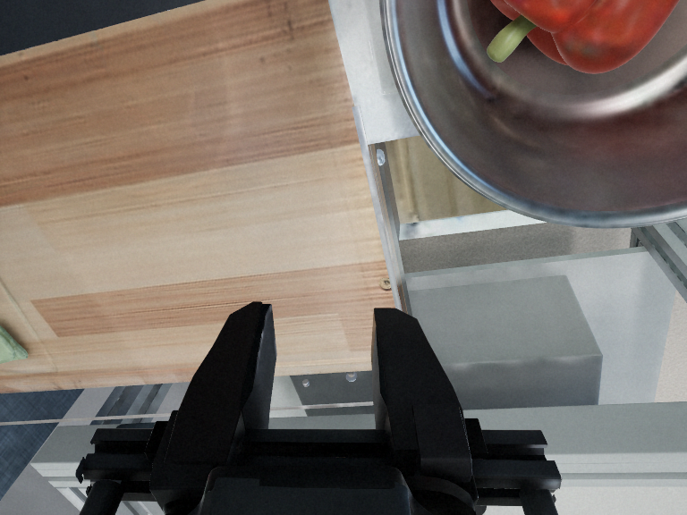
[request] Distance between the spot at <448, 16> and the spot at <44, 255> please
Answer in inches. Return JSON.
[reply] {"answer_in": 9.3}
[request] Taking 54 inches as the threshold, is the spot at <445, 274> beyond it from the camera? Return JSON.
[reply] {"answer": false}
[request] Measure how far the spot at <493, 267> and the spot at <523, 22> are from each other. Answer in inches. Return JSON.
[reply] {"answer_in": 20.2}
